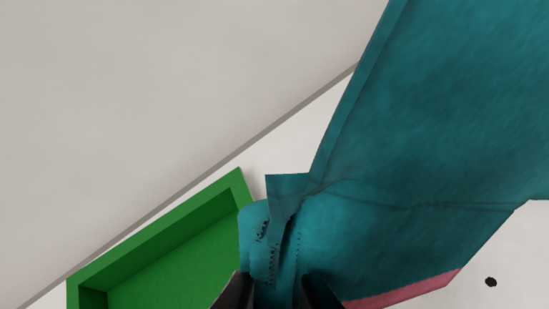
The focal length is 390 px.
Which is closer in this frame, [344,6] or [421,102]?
[421,102]

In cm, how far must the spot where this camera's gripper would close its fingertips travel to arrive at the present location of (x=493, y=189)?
8.3

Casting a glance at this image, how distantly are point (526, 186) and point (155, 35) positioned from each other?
1.309 feet

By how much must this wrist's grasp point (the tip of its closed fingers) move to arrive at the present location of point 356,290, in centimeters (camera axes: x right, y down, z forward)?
(2.9, 0.5, 2.1)

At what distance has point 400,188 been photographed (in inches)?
4.34

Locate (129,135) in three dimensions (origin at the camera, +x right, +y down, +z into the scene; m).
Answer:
(-0.193, -0.025, 0.517)

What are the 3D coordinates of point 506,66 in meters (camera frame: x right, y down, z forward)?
(0.053, -0.020, 0.088)

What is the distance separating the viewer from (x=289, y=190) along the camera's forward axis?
9.5 cm

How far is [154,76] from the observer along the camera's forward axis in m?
0.473

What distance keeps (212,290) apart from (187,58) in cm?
29.8

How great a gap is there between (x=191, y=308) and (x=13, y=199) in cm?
27.5

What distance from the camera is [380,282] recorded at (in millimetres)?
144

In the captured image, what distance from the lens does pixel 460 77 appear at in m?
0.084

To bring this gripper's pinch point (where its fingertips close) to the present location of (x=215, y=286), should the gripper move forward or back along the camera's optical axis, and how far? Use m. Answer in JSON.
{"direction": "forward", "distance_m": 0.387}

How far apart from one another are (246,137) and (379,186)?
0.509 m

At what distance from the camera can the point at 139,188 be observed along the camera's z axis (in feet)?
1.937

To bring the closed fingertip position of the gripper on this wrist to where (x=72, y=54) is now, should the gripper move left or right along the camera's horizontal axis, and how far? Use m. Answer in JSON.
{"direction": "left", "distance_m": 0.217}

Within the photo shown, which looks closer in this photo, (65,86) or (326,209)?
(326,209)

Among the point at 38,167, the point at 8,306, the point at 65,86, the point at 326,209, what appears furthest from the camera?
the point at 8,306

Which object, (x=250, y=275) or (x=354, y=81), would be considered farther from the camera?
(x=250, y=275)

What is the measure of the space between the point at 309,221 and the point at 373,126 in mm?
38

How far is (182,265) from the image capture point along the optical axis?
0.545 metres

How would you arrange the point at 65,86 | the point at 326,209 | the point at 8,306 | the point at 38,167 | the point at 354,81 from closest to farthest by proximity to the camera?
the point at 354,81, the point at 326,209, the point at 65,86, the point at 38,167, the point at 8,306

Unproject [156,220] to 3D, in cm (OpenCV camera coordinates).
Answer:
(-16.2, 9.1, 53.5)

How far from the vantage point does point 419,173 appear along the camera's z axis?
108 mm

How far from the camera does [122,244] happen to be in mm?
541

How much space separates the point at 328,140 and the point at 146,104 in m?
0.451
